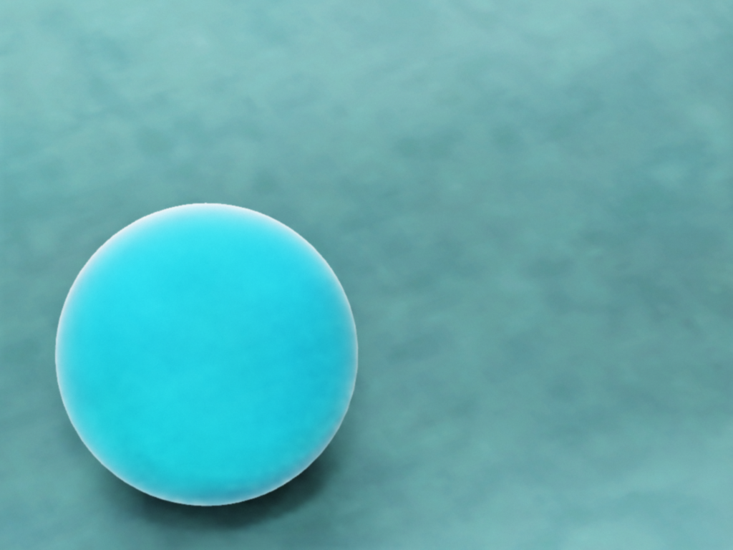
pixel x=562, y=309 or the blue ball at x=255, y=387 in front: the blue ball at x=255, y=387
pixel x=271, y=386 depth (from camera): 555 mm
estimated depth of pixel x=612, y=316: 641 mm
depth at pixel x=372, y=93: 699 mm
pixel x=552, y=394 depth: 621 mm
